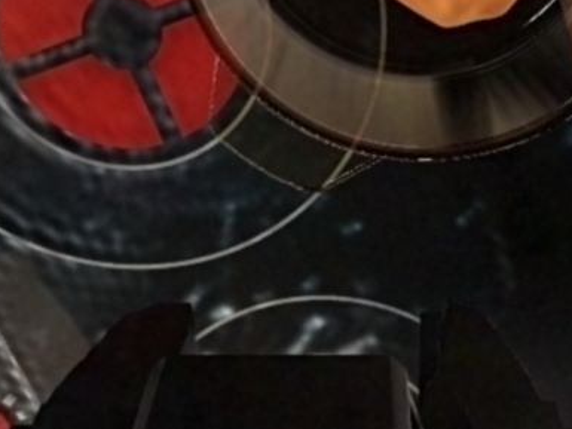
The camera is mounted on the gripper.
| estimated 3D distance, pixel (360, 205) to pixel (189, 95) | 4 centimeters |
| camera-to-pixel (189, 95) distance | 25 centimeters |
| point-to-point distance pixel (18, 362)–pixel (532, 259) | 12 centimeters |
| sensor-to-pixel (119, 339) distance | 19 centimeters |
| distance camera to pixel (532, 259) | 26 centimeters |
| pixel (18, 362) depth | 28 centimeters |
| measured depth of pixel (569, 382) | 27 centimeters |
| pixel (119, 339) to pixel (569, 382) dist | 13 centimeters |
